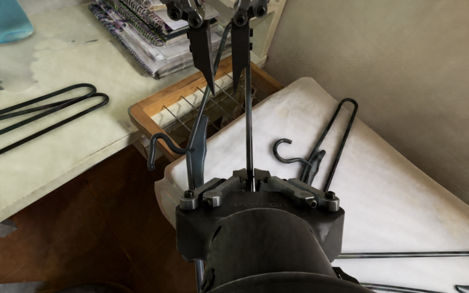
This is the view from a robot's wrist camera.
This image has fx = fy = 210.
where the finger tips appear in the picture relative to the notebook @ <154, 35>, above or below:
Below.
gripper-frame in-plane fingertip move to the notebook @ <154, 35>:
Left: 196 mm; up: 226 mm.
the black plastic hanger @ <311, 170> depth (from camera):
339 mm.
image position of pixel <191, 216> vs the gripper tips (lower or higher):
Lower.
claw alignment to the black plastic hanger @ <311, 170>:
Right: 105 mm; down: 29 mm.
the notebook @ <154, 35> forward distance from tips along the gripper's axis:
268 mm.
